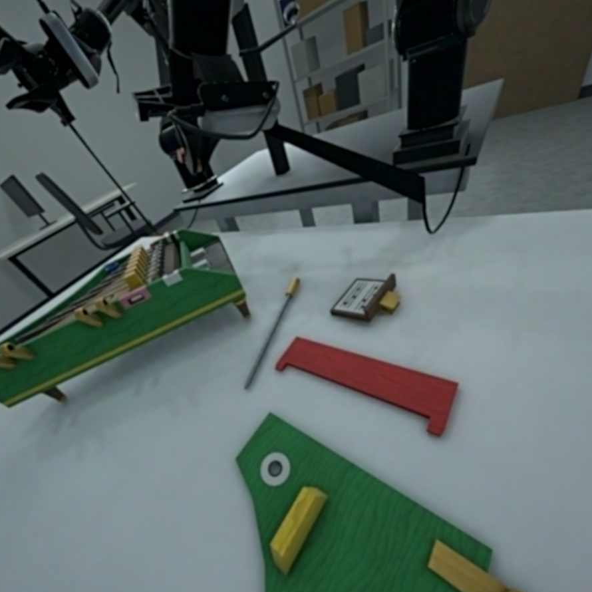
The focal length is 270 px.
Distance from the case seen at (x=155, y=291) to the lid seen at (x=328, y=549)? Roughly is fine.
=> 30 cm
What distance is the red board seen at (x=419, y=401) from the camera at? Roughly is fine.
=> 24 cm
If I'm looking through this camera, how far away is the lid seen at (x=328, y=549)? Roughly is fine.
=> 17 cm
Which of the case seen at (x=155, y=291) or the surface at (x=409, y=47) is the shorter distance from the camera?
=> the case seen at (x=155, y=291)
Check whether the surface at (x=397, y=589) lies at a greater depth than the surface at (x=276, y=158).
=> no
Which is the more faraway one, the surface at (x=380, y=517) or the surface at (x=172, y=22)?
=> the surface at (x=172, y=22)
How far into the scene is the surface at (x=309, y=142), counting from the camera? Roughly is fine.
=> 34 cm
What's the depth to the surface at (x=233, y=209)? Roughly is fine.
=> 71 cm
